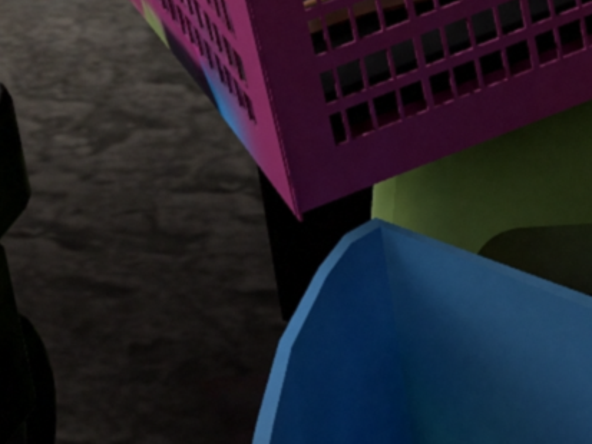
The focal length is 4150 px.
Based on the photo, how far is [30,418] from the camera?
94.53 inches

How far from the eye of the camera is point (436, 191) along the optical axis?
6.562ft

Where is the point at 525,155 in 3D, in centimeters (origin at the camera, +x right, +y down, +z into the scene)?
(11.0, -3.2, 198.9)

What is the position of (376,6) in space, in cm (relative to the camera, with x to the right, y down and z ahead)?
(3.8, -10.1, 194.2)

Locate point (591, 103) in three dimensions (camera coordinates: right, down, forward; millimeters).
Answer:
(141, -56, 1976)

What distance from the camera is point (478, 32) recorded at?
192.7 cm

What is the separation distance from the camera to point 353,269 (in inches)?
76.00

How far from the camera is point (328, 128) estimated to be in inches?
74.10

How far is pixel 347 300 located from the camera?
1929 millimetres

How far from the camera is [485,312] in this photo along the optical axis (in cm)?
191.0

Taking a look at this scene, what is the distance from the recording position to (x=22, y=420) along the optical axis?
2355 mm

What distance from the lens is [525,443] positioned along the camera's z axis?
1938mm
